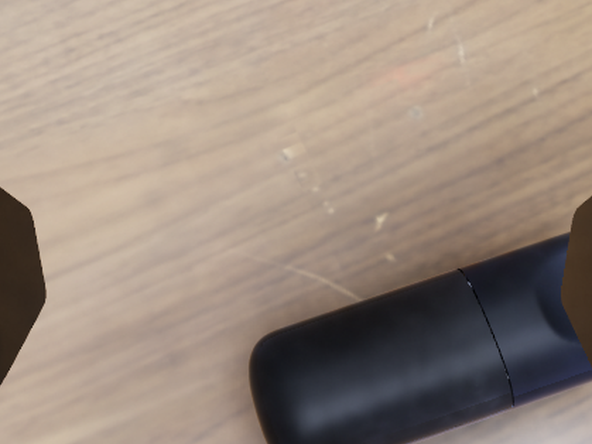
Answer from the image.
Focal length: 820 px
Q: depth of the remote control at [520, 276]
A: 0.224 m
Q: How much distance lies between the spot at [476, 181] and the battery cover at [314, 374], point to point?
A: 0.084 m
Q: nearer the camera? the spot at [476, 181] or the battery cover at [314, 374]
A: The battery cover at [314, 374]
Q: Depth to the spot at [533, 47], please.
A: 0.273 m
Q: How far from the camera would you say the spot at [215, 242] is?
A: 0.256 m
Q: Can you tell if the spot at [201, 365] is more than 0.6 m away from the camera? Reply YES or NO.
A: NO
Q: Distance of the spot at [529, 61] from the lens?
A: 0.272 m
